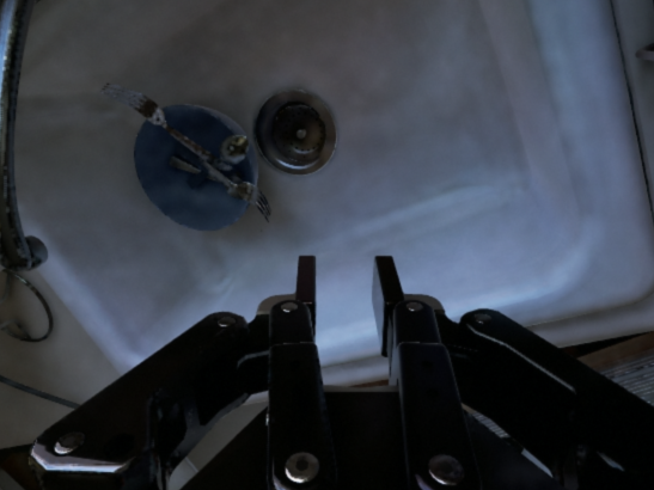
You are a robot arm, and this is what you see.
Operator: Guess how far the silver utensil located at 248,189 is from the lens.
Robot: Somewhere near 538 millimeters.
Operator: Let me know the depth of the point at 258,481.
Robot: It's about 76 millimeters away.
Operator: Judging by depth only, is the spoon located at 232,146 nearer to the viewer than the dark grey cord located at 8,380?
Robot: yes
Operator: How far back from the lens is the faucet spout located at 4,35?
Robot: I'd estimate 271 millimeters.
Operator: For this image, is the camera closer to the point at 62,128 or not, when compared with the point at 645,62?
Robot: no
Operator: Estimate the distance between the camera and the point at 384,140.
Robot: I'd say 541 millimeters.
Operator: Which of these is closer to the viewer: the point at 162,68 or the point at 514,285?
Robot: Pretty sure it's the point at 514,285.
